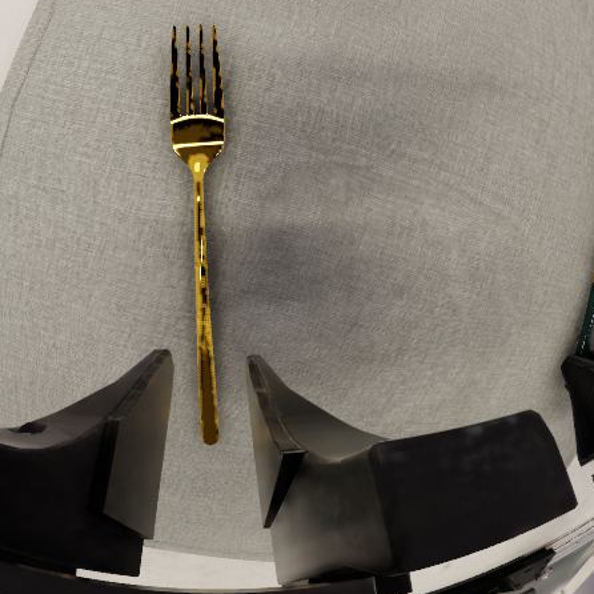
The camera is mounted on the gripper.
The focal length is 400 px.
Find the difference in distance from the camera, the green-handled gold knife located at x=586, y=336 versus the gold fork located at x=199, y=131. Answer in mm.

88

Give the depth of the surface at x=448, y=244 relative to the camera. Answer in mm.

204

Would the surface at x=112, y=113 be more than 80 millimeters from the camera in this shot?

yes

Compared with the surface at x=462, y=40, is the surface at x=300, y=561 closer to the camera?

yes

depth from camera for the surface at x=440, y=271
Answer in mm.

208

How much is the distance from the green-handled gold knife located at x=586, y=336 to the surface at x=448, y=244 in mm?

150

